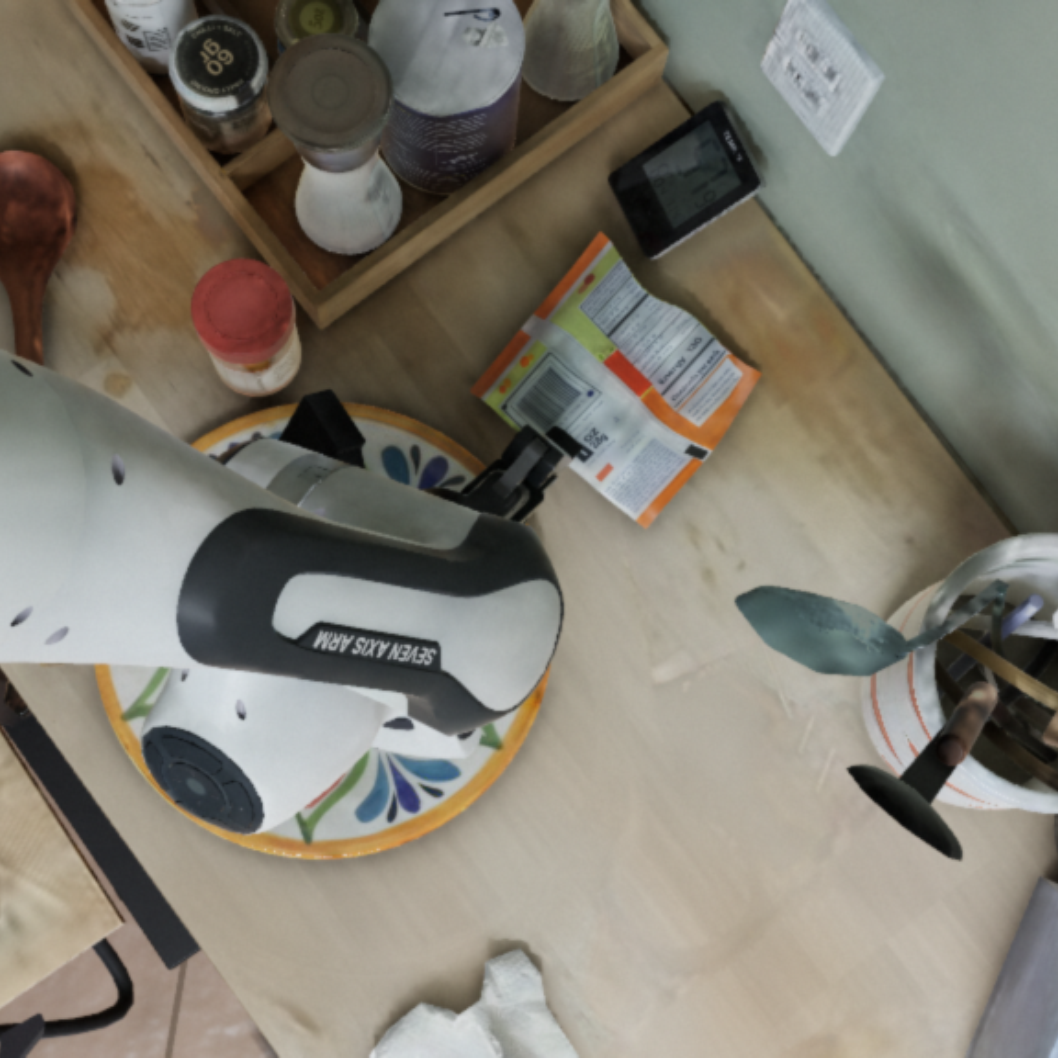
Operator: Can the hand, opened 0.3 m, get around the snack packet located at [630, 370]?
Robot: yes
Operator: how far away is the wooden spice tray located at [333, 291] from the snack packet located at [630, 370]
Robot: around 0.18 m
Operator: How far into the scene is the wooden spice tray located at [333, 291], counting from the camera?
Robot: around 1.19 m
